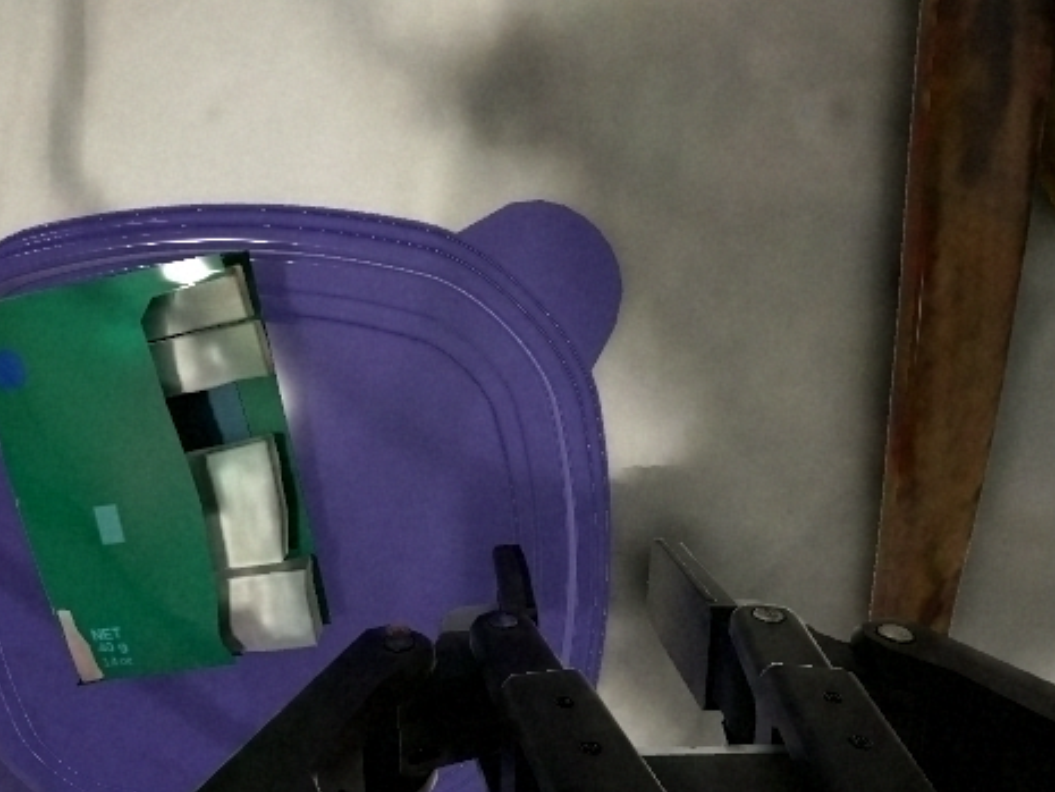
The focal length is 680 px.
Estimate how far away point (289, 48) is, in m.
0.144
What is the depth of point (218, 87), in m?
0.146
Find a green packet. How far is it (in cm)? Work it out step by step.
Location: (196, 514)
Edges: (96, 279), (183, 671)
Size in pixels = sqrt((183 - 96)^2 + (671 - 279)^2) = 402 px
Real size ≈ 8.8 cm
Distance from the camera = focal length * real size / size in pixels = 680 * 8.8 / 402 = 14.9 cm
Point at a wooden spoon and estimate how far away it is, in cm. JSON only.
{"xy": [935, 402], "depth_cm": 14.8}
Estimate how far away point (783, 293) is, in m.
0.154
